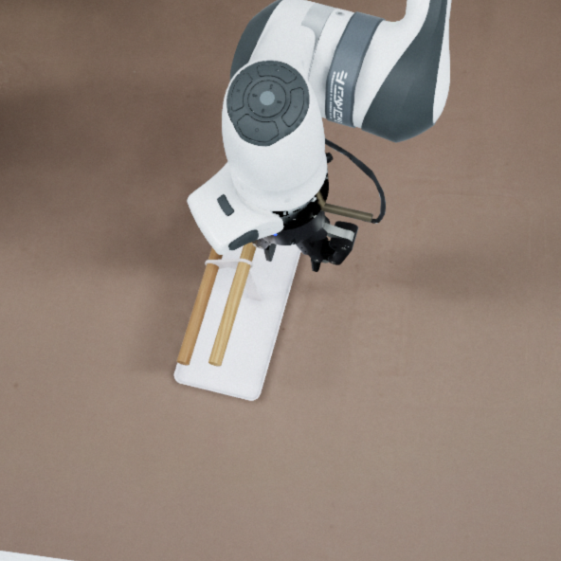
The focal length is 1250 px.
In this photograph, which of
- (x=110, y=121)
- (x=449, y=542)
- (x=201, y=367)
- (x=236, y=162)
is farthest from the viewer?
(x=110, y=121)

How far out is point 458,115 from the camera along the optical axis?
5.162 ft

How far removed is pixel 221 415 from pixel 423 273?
0.967 feet

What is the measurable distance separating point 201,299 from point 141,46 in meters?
0.42

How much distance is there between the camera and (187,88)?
1.61m

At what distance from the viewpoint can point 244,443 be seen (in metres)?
1.44

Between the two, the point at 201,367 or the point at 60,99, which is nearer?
the point at 201,367

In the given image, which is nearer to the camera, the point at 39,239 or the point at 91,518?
the point at 91,518

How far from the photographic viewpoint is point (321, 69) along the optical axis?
1073 mm

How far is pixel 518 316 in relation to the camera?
4.836 ft

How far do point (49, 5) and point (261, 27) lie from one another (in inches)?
26.45

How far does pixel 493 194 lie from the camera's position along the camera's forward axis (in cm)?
153.1

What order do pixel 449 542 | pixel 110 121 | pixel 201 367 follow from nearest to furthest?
1. pixel 449 542
2. pixel 201 367
3. pixel 110 121

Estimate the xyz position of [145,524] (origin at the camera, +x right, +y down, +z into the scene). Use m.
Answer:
(-0.153, 0.276, 1.417)

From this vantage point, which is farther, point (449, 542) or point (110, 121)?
point (110, 121)

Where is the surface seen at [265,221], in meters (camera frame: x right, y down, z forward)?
(-0.013, -0.054, 1.140)

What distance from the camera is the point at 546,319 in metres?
1.47

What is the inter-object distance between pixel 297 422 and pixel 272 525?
12.2 cm

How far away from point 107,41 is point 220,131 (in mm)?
205

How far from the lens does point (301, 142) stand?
3.389ft

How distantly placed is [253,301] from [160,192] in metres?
0.19

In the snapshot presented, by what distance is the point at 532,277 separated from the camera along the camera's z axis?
4.889ft

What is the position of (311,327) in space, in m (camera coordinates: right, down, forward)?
(0.037, 0.056, 1.487)
